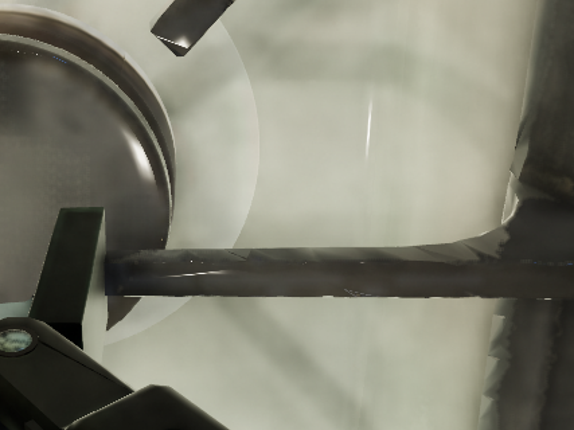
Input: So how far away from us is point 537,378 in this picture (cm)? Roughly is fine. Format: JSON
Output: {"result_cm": 20}
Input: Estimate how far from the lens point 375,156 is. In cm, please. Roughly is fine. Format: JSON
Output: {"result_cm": 21}
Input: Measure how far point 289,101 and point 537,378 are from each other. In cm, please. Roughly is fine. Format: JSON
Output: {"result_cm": 7}
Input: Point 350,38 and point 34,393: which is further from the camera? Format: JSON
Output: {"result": "point 350,38"}
